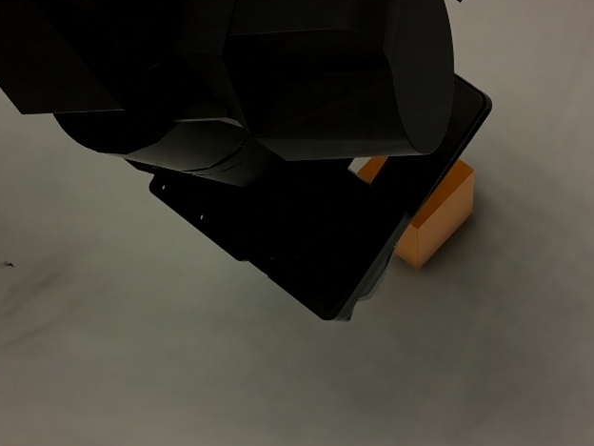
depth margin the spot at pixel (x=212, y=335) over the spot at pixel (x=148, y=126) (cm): 26.8
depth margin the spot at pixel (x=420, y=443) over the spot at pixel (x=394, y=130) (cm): 26.3
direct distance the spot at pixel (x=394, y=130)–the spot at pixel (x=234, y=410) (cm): 30.3
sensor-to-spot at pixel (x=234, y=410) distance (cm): 81.3
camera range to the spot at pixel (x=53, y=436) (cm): 81.2
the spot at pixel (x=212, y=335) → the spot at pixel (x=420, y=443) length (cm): 10.8
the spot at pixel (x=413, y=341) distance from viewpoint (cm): 82.4
